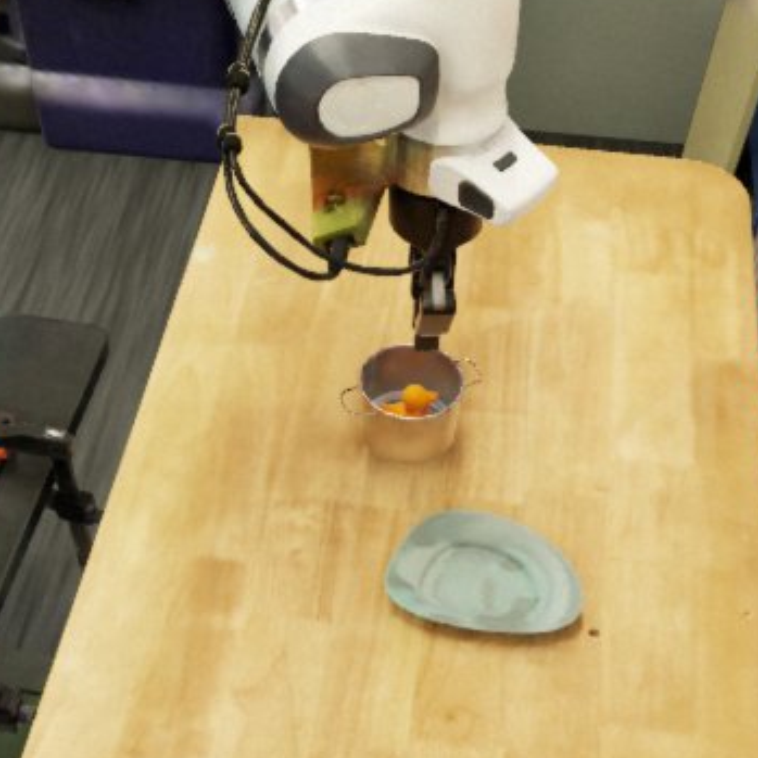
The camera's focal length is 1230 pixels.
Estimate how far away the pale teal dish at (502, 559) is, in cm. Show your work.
True span ≈ 16.5 cm
Edges: (393, 554), (584, 592)
Span in pixels = √((584 - 393)² + (592 - 554)²) = 195 px
Distance = focal length · true span / span in pixels = 1230 · 16.5 / 195 = 104.1 cm
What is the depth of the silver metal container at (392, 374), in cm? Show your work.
True span ≈ 9.8 cm
Edges: (358, 379), (455, 422)
Span in pixels = √((455 - 358)² + (422 - 379)²) = 106 px
Distance = focal length · true span / span in pixels = 1230 · 9.8 / 106 = 113.7 cm
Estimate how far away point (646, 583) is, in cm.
107.3
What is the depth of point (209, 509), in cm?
112.0
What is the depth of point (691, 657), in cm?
103.0
